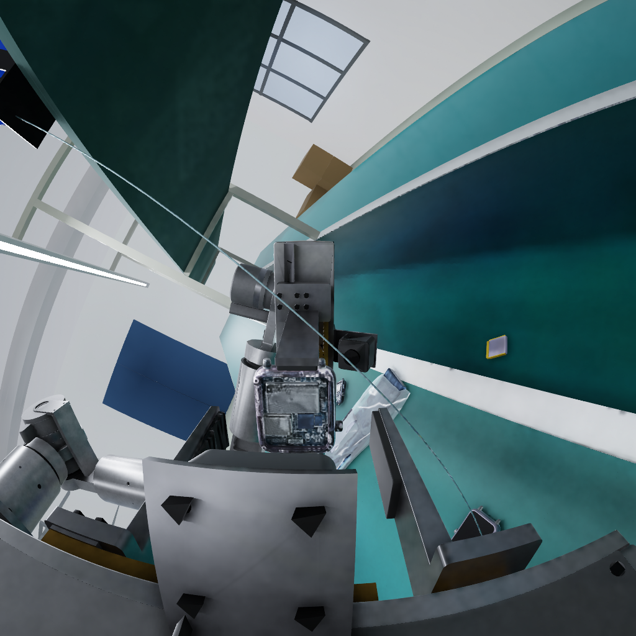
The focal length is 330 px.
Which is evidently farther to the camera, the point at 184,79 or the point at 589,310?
the point at 184,79

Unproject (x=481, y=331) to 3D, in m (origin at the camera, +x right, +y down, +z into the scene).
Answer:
(0.202, 0.017, 0.370)

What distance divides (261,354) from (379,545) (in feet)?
0.976

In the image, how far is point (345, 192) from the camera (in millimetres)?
1361

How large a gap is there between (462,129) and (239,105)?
50.5cm

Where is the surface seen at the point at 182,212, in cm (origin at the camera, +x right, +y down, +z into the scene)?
(-30.7, -23.8, 66.9)

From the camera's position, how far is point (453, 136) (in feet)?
2.142

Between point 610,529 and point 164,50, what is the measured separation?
0.528 meters

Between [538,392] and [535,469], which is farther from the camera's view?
[538,392]

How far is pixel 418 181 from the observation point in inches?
28.38

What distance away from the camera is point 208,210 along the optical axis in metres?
1.050

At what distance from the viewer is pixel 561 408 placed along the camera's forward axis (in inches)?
8.97

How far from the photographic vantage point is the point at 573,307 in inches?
10.17

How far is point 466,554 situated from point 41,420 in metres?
0.670

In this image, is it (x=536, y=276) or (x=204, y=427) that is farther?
(x=536, y=276)

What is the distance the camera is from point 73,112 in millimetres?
144

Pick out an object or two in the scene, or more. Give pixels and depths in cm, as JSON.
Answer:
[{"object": "watch module", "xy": [290, 424], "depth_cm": 15.6}, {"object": "small square block", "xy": [492, 346], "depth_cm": 33.7}]

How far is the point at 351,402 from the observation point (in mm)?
568
